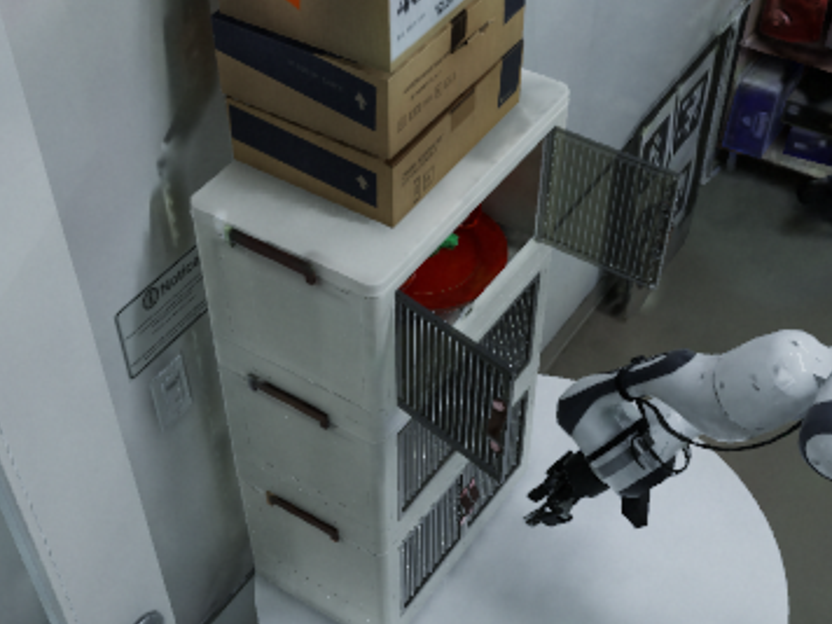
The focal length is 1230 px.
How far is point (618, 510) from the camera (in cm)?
220.8
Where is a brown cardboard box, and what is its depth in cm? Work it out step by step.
Pixel: (480, 40)
Opposite edges: (222, 92), (493, 65)
Span in pixels = sqrt((493 - 222)**2 + (92 - 65)**2) = 272 px
Physical span ~ 33.5 cm
Distance from the camera = focal length * physical span / span in pixels = 1230 * 33.5 / 272 = 151.5 cm
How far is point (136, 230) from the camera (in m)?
1.600
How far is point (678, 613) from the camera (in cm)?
206.6
